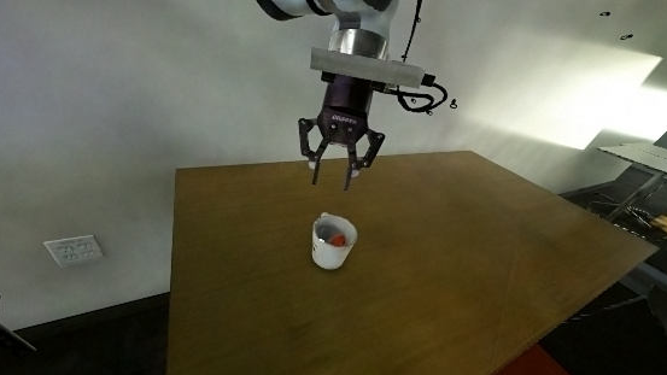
pixel x=200, y=183 rearward offset from the white cup at x=328, y=229: 11.4 centimeters.
pixel x=444, y=204 camera depth: 86.5 centimeters.
true distance pixel x=468, y=258 to the white cup at x=328, y=229: 39.4 centimeters.
